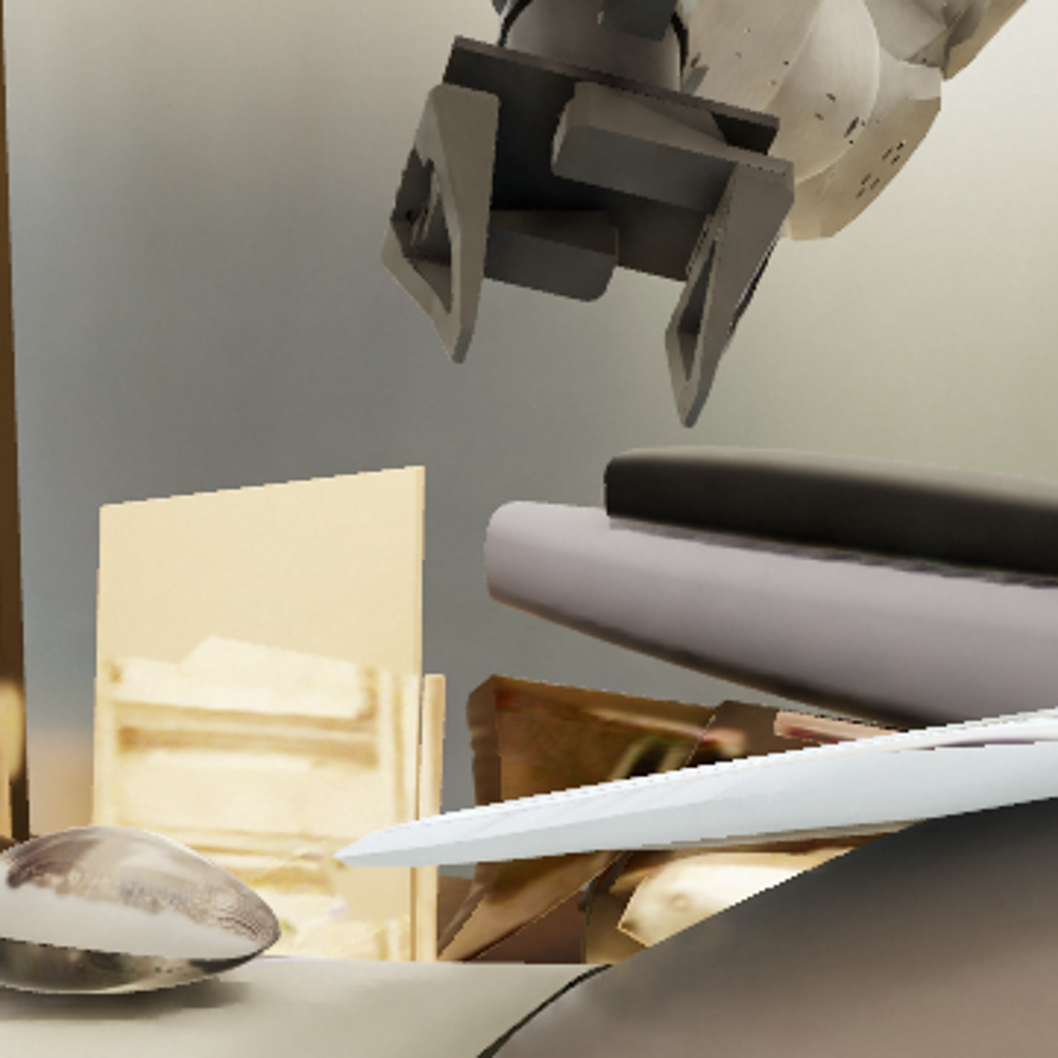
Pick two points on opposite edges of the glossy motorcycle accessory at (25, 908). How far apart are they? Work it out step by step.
True size ≈ 4.0 cm
Edge pixels: (18, 987), (31, 841)
Apparent size = √((31 - 18)² + (987 - 841)²) = 147 px
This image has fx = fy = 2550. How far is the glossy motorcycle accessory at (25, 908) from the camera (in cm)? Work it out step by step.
Distance = focal length × true size / apparent size = 2550 × 4.0 / 147 = 69.4 cm
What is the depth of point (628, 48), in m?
0.789
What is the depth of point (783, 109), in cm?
103.3
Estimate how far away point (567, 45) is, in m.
0.788
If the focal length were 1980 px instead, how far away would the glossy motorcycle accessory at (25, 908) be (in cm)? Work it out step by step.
Distance = focal length × true size / apparent size = 1980 × 4.0 / 147 = 53.9 cm
